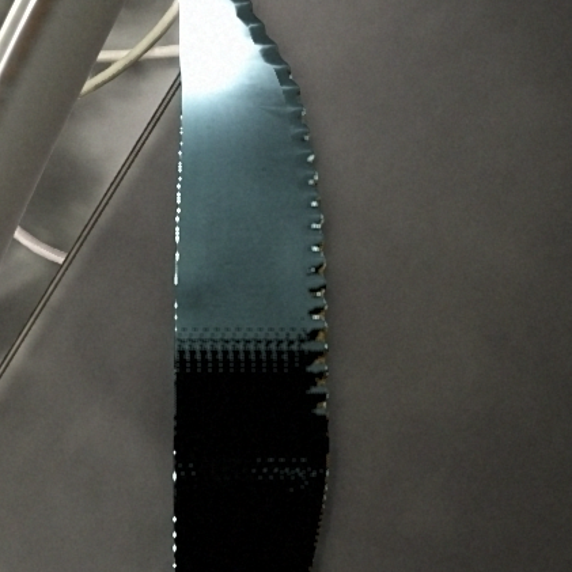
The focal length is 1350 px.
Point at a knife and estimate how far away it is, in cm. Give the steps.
Pixel: (234, 163)
Opposite edges: (173, 345), (327, 345)
Apparent span = 327 - 173 = 154 px
Real span ~ 1.8 cm
Depth = focal length * real span / apparent span = 1350 * 1.8 / 154 = 15.8 cm
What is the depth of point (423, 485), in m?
0.16
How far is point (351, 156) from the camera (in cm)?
16.4
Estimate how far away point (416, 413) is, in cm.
16.3
